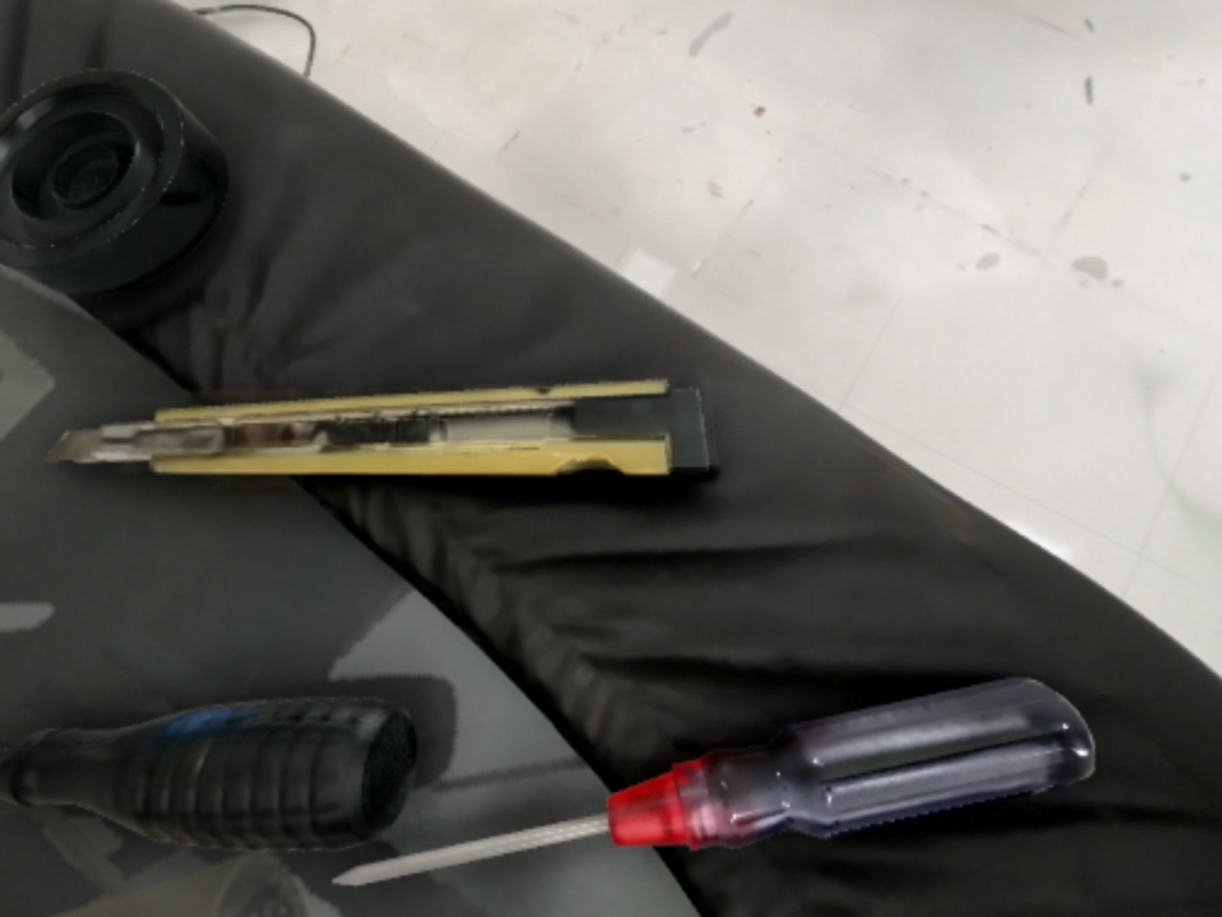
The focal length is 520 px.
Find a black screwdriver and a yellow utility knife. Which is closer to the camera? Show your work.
Black screwdriver: pixel (282, 756), depth: about 8.9 cm
Yellow utility knife: pixel (485, 421), depth: about 11.2 cm
Compare the depths: 8.9 < 11.2
Answer: black screwdriver
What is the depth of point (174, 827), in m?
0.090
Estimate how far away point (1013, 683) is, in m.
0.088
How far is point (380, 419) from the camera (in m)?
0.111
